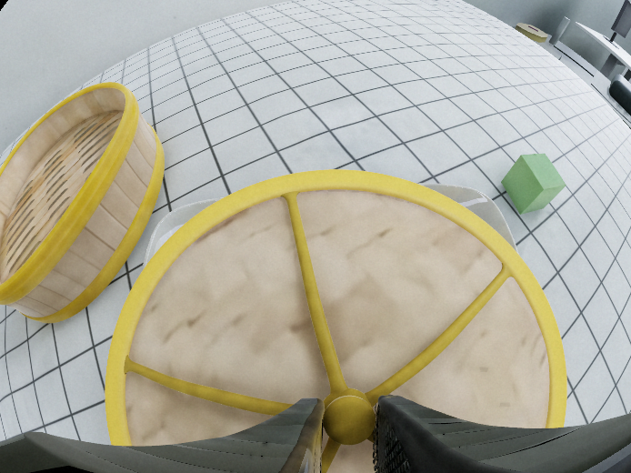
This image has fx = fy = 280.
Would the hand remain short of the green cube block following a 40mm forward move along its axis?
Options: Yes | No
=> Yes
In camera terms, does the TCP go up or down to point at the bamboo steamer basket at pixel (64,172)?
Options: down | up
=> up
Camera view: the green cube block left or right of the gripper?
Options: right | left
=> right
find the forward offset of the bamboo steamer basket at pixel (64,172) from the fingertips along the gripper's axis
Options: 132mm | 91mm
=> 91mm
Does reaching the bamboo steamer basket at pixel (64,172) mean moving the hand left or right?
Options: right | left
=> left
